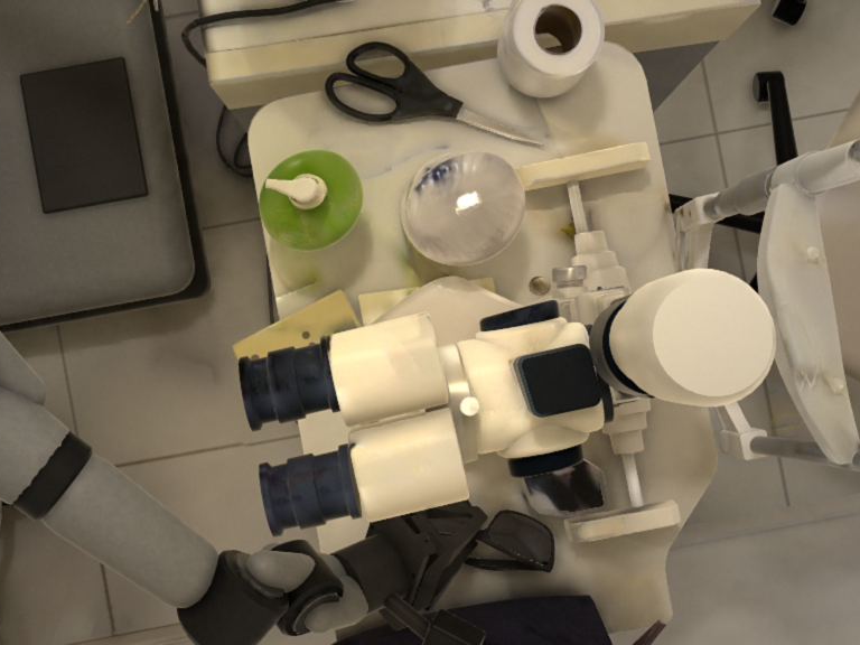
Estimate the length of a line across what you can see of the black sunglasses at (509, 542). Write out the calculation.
Actual span ~ 5.3 cm
Endpoints: (509, 570), (511, 510)
Apparent span = sqrt((511 - 509)**2 + (570 - 510)**2) = 60 px
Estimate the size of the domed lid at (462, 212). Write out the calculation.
Actual span ~ 10.4 cm
Endpoints: (422, 254), (510, 165)
Apparent span = sqrt((510 - 422)**2 + (254 - 165)**2) = 125 px
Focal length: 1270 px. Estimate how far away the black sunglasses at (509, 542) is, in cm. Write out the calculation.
Depth = focal length * actual span / apparent span = 1270 * 5.3 / 60 = 112.2 cm
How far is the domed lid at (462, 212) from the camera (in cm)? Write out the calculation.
Depth = focal length * actual span / apparent span = 1270 * 10.4 / 125 = 105.7 cm
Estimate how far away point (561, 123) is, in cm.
114.9
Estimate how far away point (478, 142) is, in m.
1.15
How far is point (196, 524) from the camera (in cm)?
195.8
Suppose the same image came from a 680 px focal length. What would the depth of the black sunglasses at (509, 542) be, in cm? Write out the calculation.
Depth = focal length * actual span / apparent span = 680 * 5.3 / 60 = 60.1 cm
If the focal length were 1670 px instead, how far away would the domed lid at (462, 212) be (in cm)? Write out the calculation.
Depth = focal length * actual span / apparent span = 1670 * 10.4 / 125 = 138.9 cm
